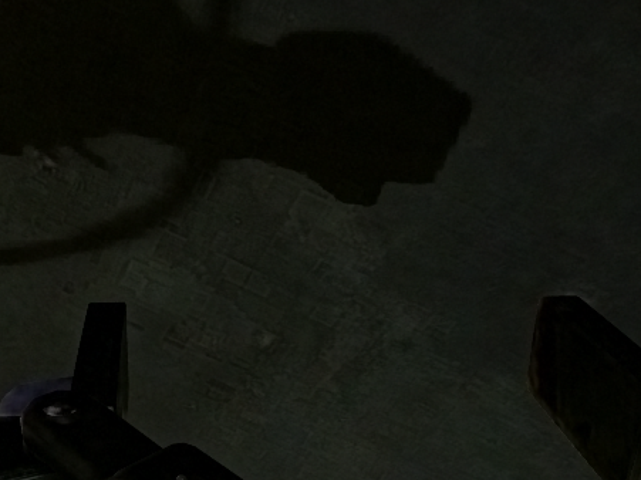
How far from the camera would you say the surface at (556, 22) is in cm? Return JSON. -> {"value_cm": 18.4}
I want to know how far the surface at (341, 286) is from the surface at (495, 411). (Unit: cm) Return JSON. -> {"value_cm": 7.4}
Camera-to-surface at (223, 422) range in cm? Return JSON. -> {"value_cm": 30.1}
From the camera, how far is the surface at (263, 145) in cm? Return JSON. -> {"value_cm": 21.8}
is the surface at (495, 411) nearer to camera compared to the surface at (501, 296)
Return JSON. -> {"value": false}
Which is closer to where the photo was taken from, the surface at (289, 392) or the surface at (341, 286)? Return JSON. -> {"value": "surface at (341, 286)"}
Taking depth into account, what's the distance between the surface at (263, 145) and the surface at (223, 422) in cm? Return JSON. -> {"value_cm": 12.9}
